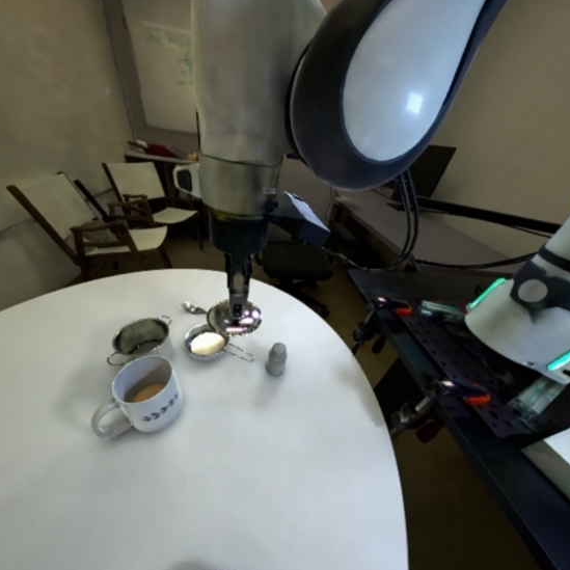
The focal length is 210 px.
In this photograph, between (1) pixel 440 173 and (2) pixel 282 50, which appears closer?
(2) pixel 282 50

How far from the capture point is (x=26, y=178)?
3.888ft

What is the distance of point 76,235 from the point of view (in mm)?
1187

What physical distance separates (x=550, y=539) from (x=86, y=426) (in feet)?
2.023

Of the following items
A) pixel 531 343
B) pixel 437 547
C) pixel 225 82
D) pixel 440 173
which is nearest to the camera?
pixel 225 82

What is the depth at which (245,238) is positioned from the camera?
9.88 inches

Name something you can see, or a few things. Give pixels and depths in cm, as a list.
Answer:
- white mug (153,374): 36.3 cm
- steel pot (140,341): 45.7 cm
- steel lid (215,317): 34.8 cm
- armchair (184,217): 199.3 cm
- small steel pan (215,343): 49.3 cm

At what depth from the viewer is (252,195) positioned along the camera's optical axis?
8.66 inches

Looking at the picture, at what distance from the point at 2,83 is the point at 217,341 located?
178.7 centimetres

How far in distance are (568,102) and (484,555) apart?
6.822ft

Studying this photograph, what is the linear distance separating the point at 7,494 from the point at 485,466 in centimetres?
62.0

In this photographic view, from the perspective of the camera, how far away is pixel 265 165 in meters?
0.215

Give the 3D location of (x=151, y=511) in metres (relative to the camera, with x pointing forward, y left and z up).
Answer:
(0.259, 0.179, -0.303)

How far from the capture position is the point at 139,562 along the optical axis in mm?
225

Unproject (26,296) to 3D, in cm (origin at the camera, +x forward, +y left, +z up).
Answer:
(119.7, 152.6, -7.7)

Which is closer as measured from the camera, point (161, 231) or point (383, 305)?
point (383, 305)

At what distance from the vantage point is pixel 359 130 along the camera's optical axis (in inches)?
5.05

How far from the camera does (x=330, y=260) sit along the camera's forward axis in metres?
1.634
